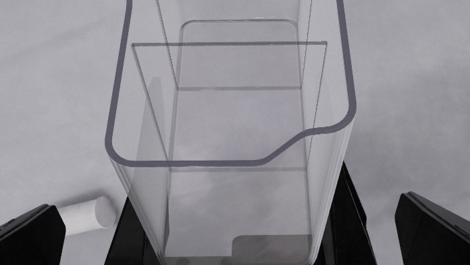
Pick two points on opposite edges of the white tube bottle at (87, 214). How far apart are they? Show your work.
Actual span ≈ 2.3 cm
Edge pixels: (84, 202), (92, 230)
Span in the image = √((92 - 84)² + (230 - 202)²) = 29 px
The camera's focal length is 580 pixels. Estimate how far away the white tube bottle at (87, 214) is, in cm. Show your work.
Distance = focal length × actual span / span in the image = 580 × 2.3 / 29 = 46.0 cm
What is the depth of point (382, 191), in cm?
41.0
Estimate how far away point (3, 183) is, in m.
0.49
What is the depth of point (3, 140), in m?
0.47
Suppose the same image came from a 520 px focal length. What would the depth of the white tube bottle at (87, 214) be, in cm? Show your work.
Distance = focal length × actual span / span in the image = 520 × 2.3 / 29 = 41.2 cm
